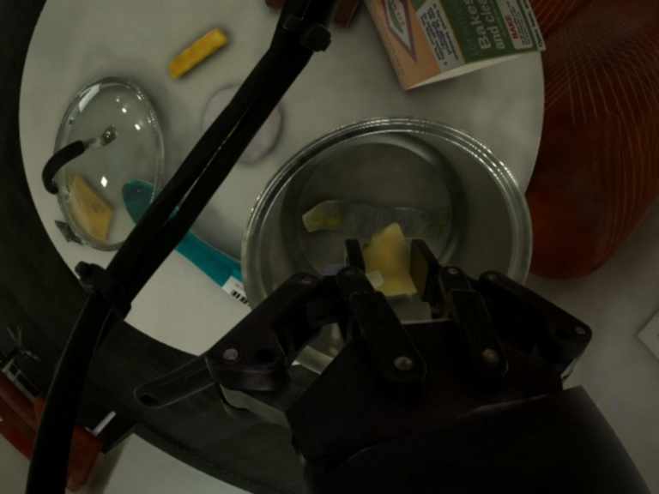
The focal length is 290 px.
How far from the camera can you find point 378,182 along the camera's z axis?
231 mm

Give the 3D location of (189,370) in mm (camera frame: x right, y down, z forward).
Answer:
(-98, 86, 176)

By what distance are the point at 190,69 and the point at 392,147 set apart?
0.601 ft

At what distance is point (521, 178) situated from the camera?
228 millimetres

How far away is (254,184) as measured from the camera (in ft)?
0.779

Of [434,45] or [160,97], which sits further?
[160,97]

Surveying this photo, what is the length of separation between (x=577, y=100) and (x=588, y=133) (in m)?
0.068

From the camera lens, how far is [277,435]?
1589 mm

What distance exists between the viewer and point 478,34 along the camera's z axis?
89 millimetres

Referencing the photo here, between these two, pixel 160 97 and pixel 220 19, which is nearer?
pixel 220 19

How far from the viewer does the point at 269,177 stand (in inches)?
9.25

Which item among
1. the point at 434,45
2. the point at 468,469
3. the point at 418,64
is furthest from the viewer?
the point at 418,64

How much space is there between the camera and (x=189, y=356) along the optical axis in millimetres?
1310

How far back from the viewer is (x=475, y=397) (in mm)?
62

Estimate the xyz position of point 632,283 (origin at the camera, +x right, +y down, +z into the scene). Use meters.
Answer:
(0.348, 0.042, 0.202)

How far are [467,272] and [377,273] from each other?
10.5 cm

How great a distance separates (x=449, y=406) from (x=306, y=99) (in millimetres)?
220
